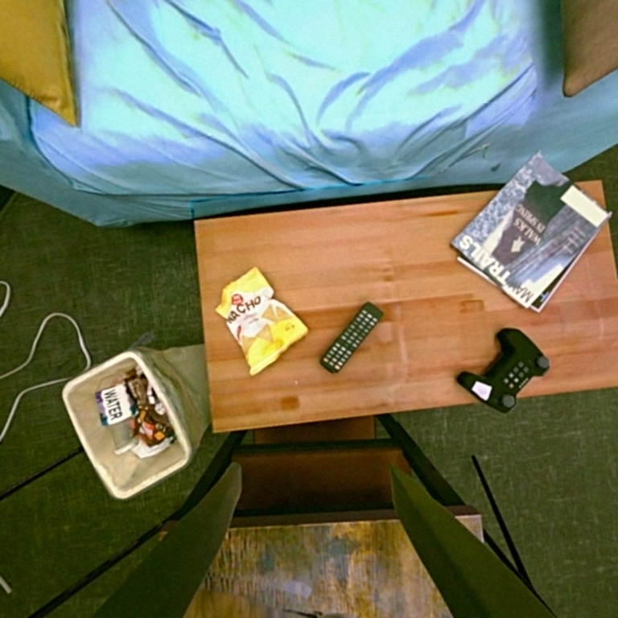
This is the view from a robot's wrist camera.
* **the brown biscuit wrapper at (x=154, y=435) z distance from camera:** 49.9 cm
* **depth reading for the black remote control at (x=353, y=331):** 37.7 cm
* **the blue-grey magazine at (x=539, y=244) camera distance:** 39.4 cm
